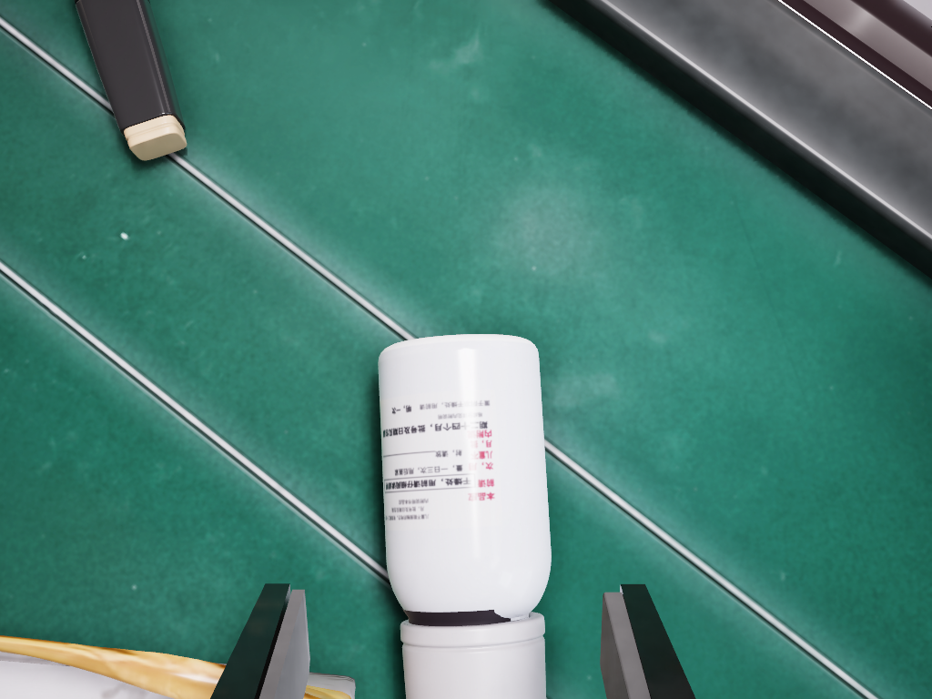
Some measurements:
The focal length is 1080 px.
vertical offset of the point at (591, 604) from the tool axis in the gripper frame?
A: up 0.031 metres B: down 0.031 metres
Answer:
B
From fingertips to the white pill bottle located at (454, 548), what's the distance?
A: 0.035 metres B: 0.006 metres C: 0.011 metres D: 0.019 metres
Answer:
A
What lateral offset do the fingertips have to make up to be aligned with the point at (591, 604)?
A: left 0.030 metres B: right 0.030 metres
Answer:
B
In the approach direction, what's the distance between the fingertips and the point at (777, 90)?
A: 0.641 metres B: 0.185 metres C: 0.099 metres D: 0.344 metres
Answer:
C
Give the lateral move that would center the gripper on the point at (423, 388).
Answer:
left 0.007 metres
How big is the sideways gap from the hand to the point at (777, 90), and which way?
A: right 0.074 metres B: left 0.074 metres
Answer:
A
